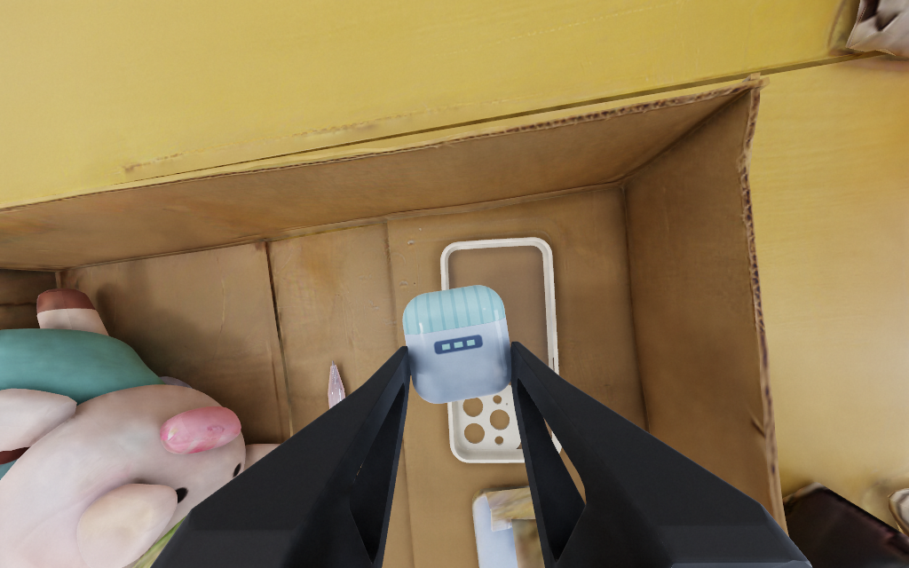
Width across the earbud case at [467, 361], please. Tell me briefly.
About 4.1 centimetres across.
Checking: how far is the earbud case at [467, 361] from my camera right now? Tell me briefly.
Depth: 10.5 centimetres.
